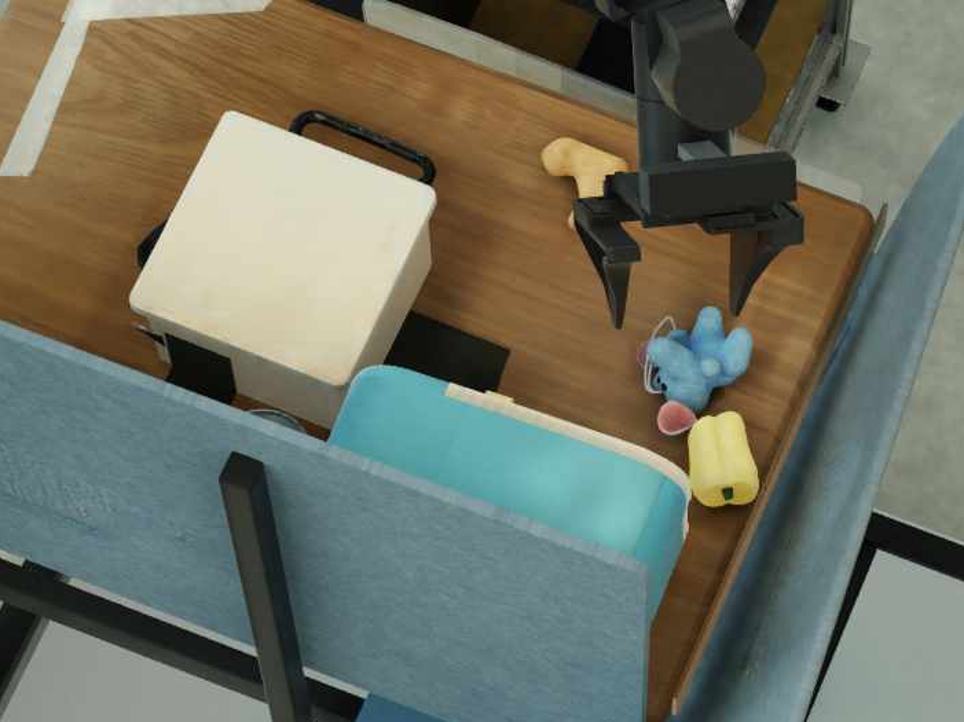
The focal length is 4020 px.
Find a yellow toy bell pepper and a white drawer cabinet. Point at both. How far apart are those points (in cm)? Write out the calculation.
Yellow toy bell pepper: at (737, 484), depth: about 256.0 cm
White drawer cabinet: at (281, 219), depth: about 253.6 cm
Gap across the image: about 33.2 cm
Depth gap = 256.0 - 253.6 = 2.4 cm
Straight-line distance = sqrt(gap across the image^2 + depth gap^2) = sqrt(33.2^2 + 2.4^2) = 33.3 cm
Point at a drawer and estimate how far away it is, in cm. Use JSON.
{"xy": [426, 161], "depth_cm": 263.0}
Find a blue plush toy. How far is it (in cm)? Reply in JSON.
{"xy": [689, 369], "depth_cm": 258.8}
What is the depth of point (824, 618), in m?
2.417
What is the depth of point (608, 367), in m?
2.623
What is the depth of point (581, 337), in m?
2.629
